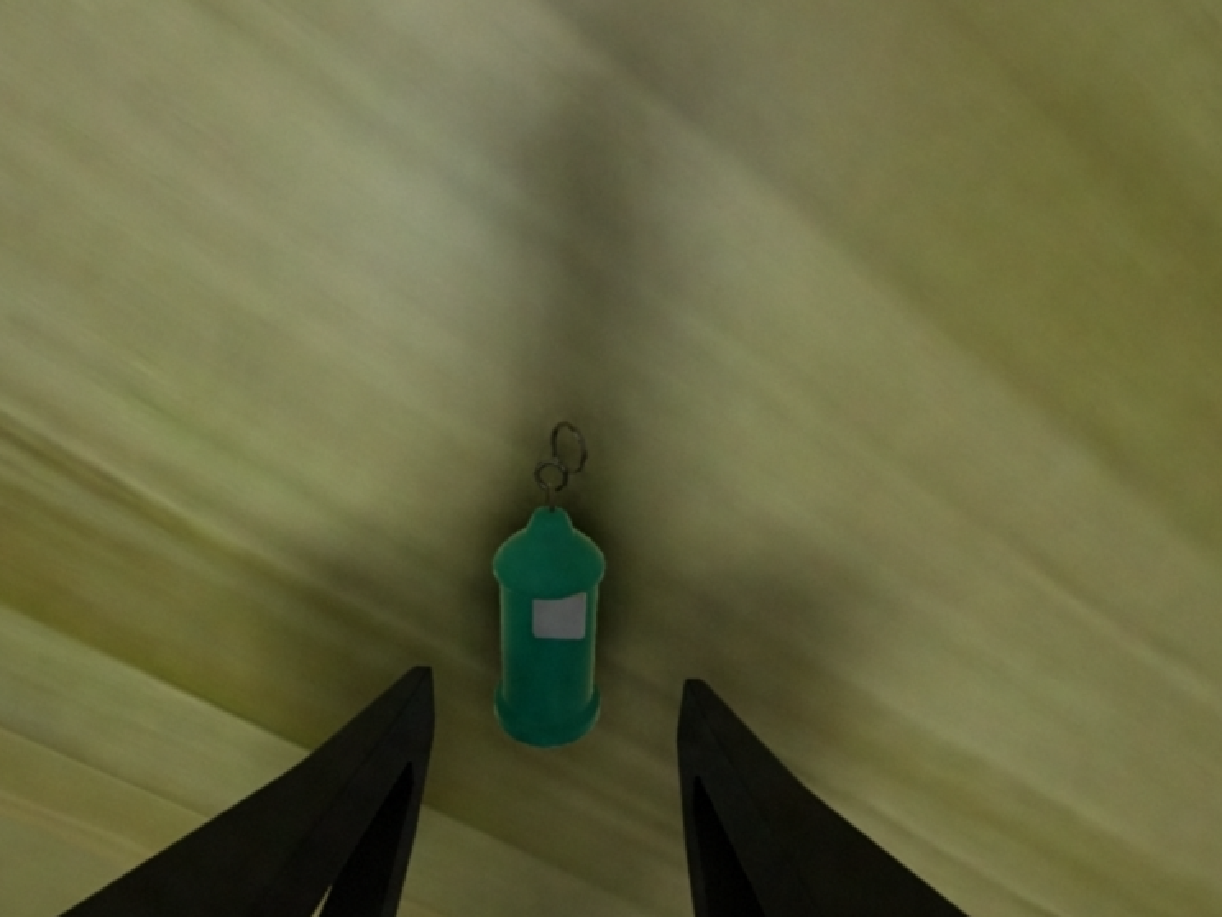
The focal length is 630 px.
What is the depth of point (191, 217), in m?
0.092
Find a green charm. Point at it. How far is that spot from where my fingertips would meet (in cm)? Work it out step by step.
Where the fingertips would meet: at (557, 703), depth: about 10.8 cm
Green charm: at (537, 559), depth: about 9.5 cm
Ahead = object depth - fingertip depth = 9.5 - 10.8 = -1.3 cm
Right of the fingertips: about -0.3 cm
Down from the fingertips: about -2.6 cm
Straight-line distance = sqrt(ahead^2 + right^2 + down^2) = sqrt((-1.3)^2 + (-0.3)^2 + (-2.6)^2) = 2.9 cm
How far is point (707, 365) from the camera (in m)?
0.099
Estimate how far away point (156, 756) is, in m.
0.137
